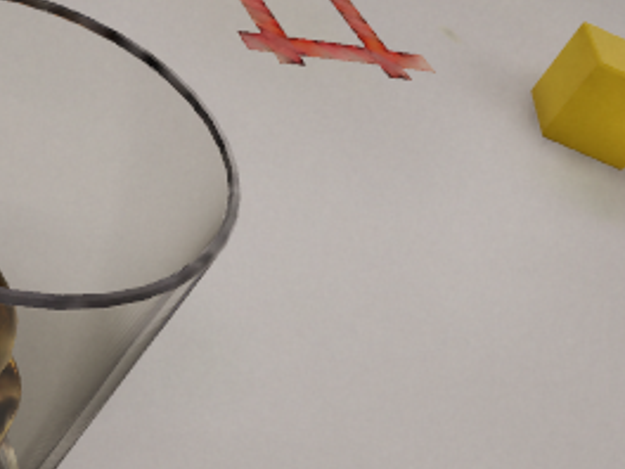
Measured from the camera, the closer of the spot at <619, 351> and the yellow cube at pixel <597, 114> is the spot at <619, 351>.
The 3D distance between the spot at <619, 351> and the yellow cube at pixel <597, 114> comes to 15 cm.
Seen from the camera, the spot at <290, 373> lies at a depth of 30 cm.
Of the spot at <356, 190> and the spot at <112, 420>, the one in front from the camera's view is the spot at <112, 420>.
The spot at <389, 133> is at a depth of 45 cm.
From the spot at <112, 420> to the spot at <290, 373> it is 7 cm.
